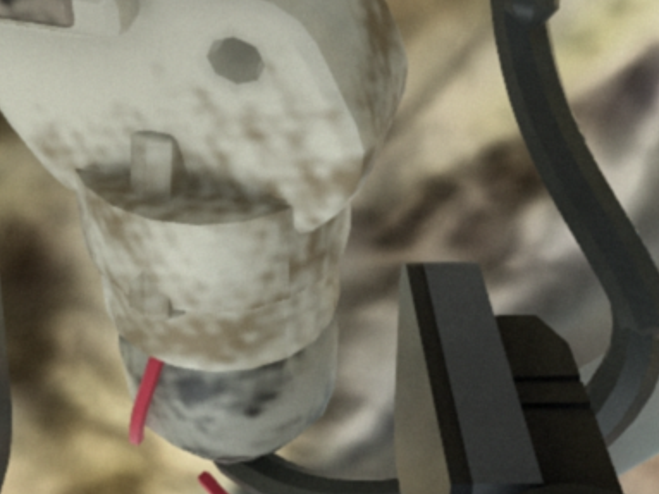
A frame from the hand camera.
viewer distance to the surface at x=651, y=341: 15.3 centimetres
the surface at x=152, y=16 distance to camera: 15.3 centimetres
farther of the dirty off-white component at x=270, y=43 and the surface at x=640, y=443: the surface at x=640, y=443
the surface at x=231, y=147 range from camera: 16.2 centimetres
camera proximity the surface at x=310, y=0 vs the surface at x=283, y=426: the surface at x=310, y=0
